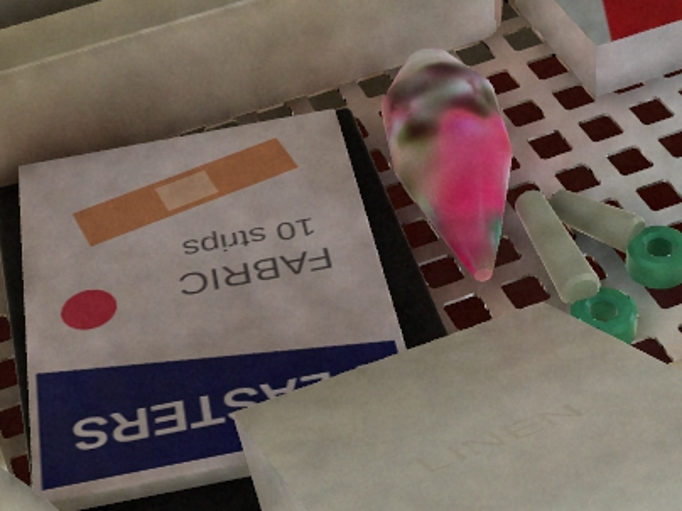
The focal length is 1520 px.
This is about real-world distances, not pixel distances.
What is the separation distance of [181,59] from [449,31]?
73mm

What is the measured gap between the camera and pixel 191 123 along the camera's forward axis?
38.4 centimetres

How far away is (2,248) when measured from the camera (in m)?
0.354

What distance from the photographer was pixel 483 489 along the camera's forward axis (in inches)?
8.31

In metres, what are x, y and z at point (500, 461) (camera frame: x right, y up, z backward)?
(0.023, -0.029, -0.219)

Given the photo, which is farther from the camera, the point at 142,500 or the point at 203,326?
the point at 203,326

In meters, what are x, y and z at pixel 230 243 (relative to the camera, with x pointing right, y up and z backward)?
(-0.025, 0.003, -0.341)

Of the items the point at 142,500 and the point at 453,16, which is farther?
the point at 453,16

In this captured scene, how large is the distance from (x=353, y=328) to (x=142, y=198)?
67 mm

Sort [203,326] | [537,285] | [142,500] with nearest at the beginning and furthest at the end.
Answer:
[142,500] → [203,326] → [537,285]

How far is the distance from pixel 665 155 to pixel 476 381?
0.438 ft

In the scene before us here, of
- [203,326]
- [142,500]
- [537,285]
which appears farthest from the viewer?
[537,285]

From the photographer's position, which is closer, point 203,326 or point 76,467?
point 76,467

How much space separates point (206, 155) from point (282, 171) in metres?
0.020

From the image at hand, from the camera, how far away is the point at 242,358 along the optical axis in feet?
1.034

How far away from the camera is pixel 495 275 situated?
1.115 ft

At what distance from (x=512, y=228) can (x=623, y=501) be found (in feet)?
0.520

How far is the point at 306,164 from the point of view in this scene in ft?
1.175

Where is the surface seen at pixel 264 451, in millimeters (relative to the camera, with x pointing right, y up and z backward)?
(-12, -32, -247)

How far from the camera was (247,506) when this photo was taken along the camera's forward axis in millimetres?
294

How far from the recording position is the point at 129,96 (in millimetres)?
372

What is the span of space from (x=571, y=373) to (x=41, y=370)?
4.87 inches

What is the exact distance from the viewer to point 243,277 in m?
0.332
